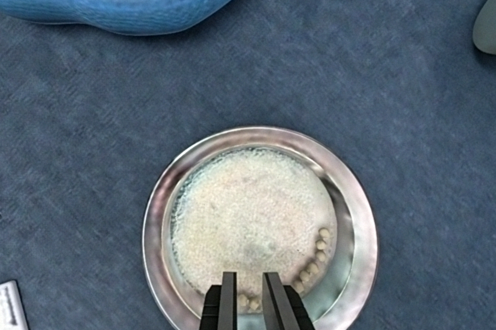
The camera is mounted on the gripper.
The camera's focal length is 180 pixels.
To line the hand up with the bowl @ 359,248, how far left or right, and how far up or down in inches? Right by 2.6 inches and up by 0.4 inches
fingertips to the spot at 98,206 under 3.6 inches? No
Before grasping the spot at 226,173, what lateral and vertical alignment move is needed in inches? Left by 0.5 inches and up by 2.0 inches
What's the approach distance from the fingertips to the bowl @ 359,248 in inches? 0.9 inches
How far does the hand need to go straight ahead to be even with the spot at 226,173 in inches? 1.7 inches
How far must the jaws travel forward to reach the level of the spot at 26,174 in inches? 2.7 inches
